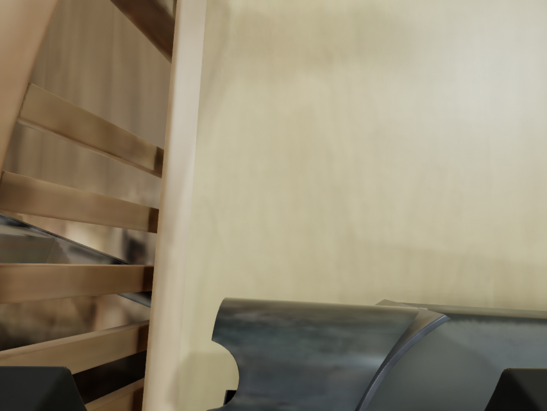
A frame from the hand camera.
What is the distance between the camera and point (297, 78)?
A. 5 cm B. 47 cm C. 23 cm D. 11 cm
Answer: C
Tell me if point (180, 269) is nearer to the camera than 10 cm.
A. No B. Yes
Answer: A
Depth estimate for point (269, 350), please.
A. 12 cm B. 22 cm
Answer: A
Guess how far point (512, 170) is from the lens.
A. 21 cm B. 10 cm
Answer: A
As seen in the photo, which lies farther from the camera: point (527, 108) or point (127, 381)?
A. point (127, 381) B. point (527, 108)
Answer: A
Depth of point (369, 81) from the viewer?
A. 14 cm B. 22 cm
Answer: B
